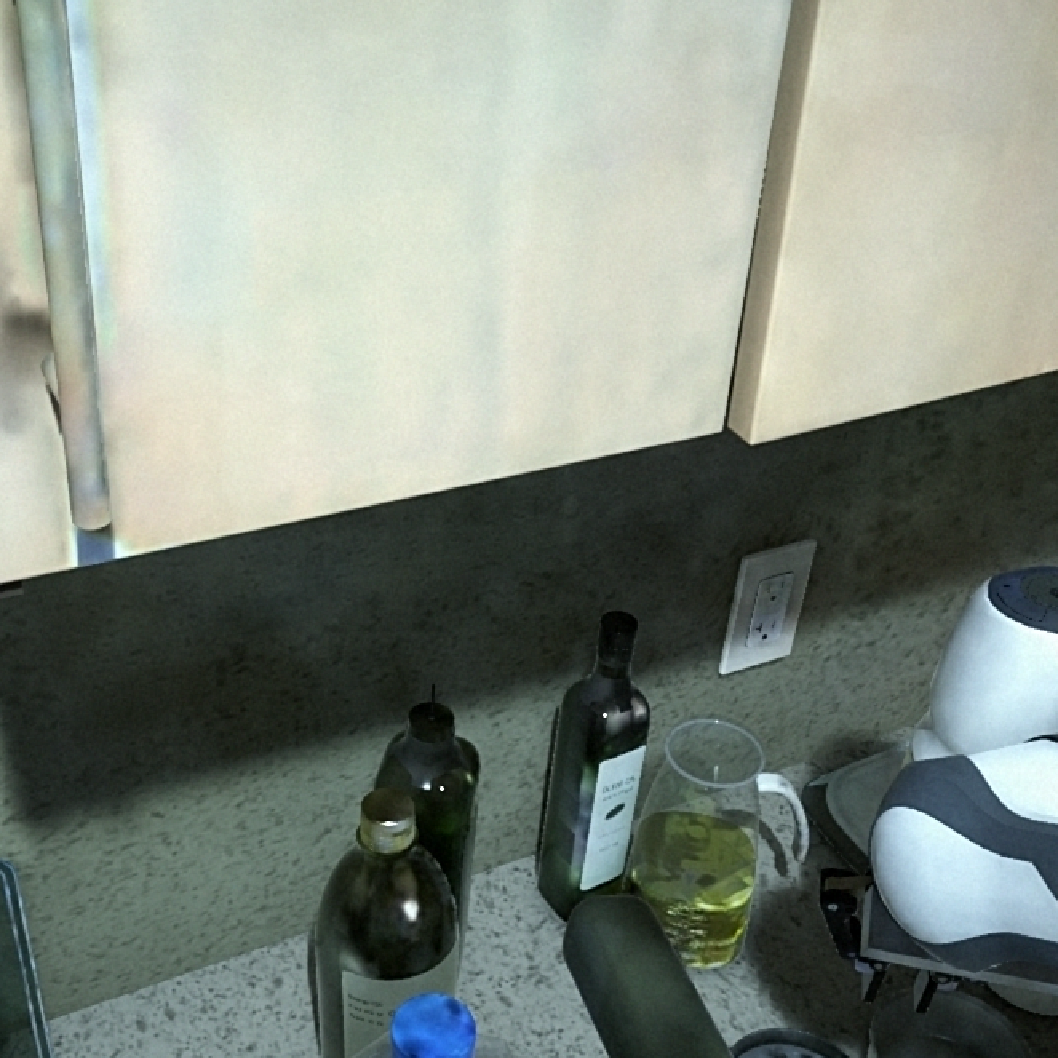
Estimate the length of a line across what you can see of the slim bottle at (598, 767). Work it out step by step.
Physical span ≈ 6.5 cm
Edges: (553, 761), (640, 773)
Apparent span = √((640 - 553)² + (773 - 761)²) = 88 px
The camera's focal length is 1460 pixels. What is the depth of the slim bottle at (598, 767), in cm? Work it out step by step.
Distance from the camera = focal length × physical span / apparent span = 1460 × 6.5 / 88 = 107.8 cm
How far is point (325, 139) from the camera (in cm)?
44.7
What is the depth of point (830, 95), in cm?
51.7
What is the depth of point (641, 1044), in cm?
43.8
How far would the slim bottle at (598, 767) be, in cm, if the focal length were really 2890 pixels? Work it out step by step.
Distance from the camera = focal length × physical span / apparent span = 2890 × 6.5 / 88 = 213.5 cm
